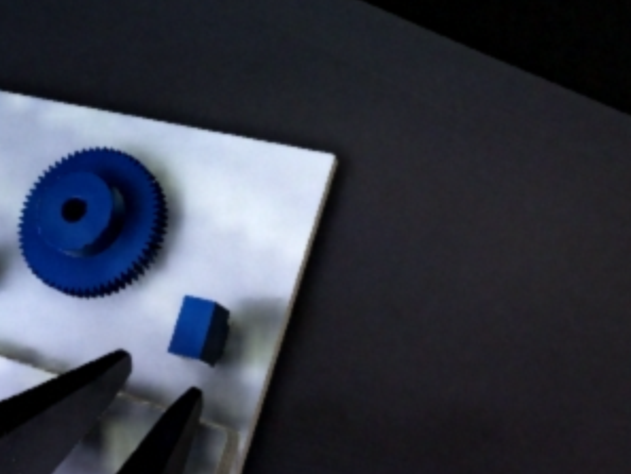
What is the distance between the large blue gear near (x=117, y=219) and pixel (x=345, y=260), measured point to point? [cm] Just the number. 9.0
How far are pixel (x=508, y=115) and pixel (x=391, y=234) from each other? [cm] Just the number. 6.4
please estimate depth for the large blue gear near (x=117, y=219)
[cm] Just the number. 29.8
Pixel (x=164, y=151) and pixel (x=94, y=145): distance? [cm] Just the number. 3.3
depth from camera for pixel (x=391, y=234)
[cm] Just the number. 29.5
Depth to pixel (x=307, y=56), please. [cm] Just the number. 32.7
